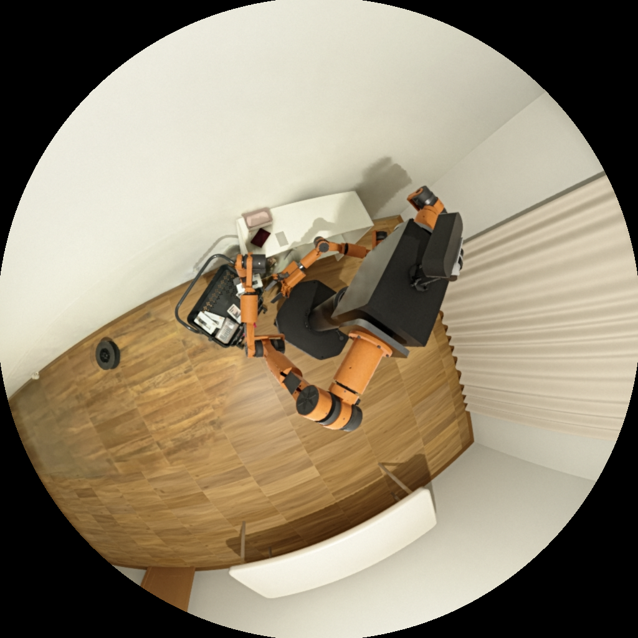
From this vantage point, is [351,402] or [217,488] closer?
[351,402]

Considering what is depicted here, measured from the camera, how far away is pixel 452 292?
190.7 centimetres

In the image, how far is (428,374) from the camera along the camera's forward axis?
6.945 ft

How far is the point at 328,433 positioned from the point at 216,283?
1548 mm

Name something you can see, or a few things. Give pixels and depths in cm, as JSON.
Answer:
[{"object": "pink plastic basket", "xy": [263, 220], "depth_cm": 114.2}, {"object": "black spool", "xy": [106, 359], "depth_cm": 133.5}]

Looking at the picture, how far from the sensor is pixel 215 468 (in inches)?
60.64

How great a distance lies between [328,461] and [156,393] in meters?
1.676

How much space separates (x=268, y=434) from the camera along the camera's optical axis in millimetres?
1697

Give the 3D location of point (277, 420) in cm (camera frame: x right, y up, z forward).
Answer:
(-35.2, -86.7, 173.0)

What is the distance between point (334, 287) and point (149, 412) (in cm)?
206.0

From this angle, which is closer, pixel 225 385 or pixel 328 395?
pixel 328 395

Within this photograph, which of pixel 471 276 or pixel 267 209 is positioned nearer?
pixel 267 209

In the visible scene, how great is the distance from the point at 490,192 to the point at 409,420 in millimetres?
2219

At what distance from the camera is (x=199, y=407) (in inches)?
62.48

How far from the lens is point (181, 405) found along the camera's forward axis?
154.8cm

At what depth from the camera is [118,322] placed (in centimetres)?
145.9

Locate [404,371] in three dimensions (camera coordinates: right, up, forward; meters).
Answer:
(0.850, -0.516, 2.050)

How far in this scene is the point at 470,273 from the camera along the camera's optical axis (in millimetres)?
1564
